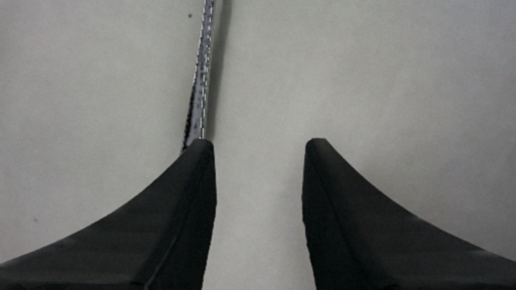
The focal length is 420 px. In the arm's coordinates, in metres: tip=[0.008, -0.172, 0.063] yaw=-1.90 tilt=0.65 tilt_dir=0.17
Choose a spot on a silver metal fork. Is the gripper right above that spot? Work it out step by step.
Silver metal fork: pixel (199, 93)
Spot straight below the gripper: (305, 167)
Error right in the image ≈ -0.044 m
Error up in the image ≈ 0.032 m
Image right, in the arm's axes = (cos(yaw), sin(yaw)) = (cos(-1.90), sin(-1.90)) = (-0.323, -0.946)
Image up, in the arm's axes = (-sin(yaw), cos(yaw)) = (0.946, -0.323)
Move = error right · image right + error up · image up = -0.044 · (-0.323, -0.946) + 0.032 · (0.946, -0.323) = (0.044, 0.031) m
New position = tip + move = (0.008, -0.172) + (0.044, 0.031) = (0.052, -0.141) m
Distance to move = √(0.044² + 0.031²) = 0.054 m
Lined up (within 0.02 m)? 0.054 ≥ 0.02, so no
